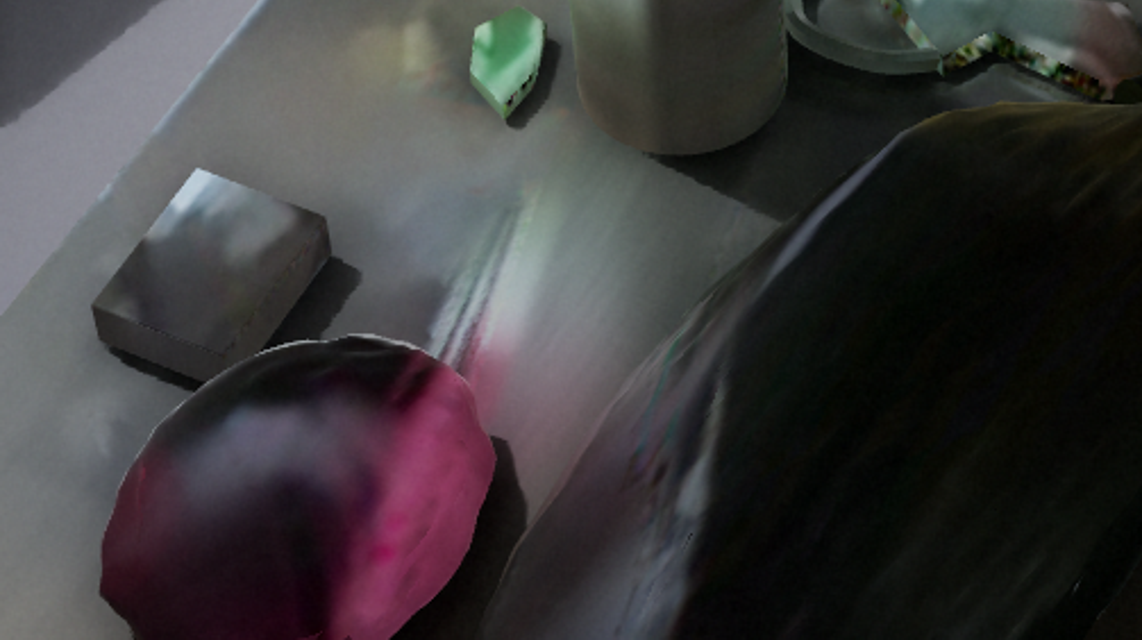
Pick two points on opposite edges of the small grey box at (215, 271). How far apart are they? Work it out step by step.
Physical size ≈ 5.0 cm
Endpoints: (150, 360), (272, 197)
Size in pixels = √((272 - 150)² + (360 - 197)²) = 204 px
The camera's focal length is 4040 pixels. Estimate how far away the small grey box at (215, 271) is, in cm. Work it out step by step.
Distance from the camera = focal length · physical size / size in pixels = 4040 · 5.0 / 204 = 99.0 cm
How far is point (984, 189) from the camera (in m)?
0.837
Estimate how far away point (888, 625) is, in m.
0.731
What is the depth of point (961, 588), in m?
0.717
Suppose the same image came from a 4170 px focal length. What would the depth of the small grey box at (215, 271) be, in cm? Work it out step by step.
Distance from the camera = focal length · physical size / size in pixels = 4170 · 5.0 / 204 = 102.2 cm
